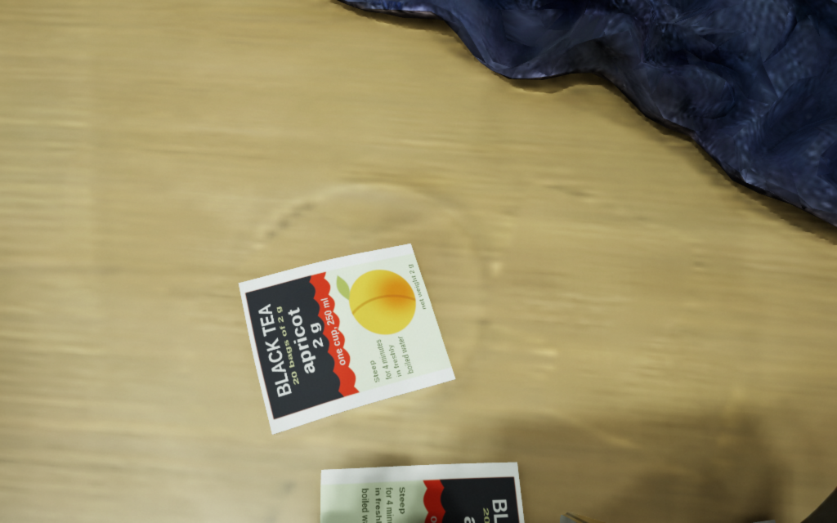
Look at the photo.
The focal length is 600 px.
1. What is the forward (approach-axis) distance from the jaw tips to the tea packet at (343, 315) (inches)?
3.2 in
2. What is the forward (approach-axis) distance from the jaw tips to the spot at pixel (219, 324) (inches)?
3.2 in
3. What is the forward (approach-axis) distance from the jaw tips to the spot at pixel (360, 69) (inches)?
7.0 in
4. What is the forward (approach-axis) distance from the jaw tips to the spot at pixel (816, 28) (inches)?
5.6 in
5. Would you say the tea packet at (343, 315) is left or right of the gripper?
left
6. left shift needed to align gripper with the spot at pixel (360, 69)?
yes
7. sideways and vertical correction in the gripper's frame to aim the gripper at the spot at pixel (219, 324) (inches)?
left: 2.7 in, up: 0.5 in
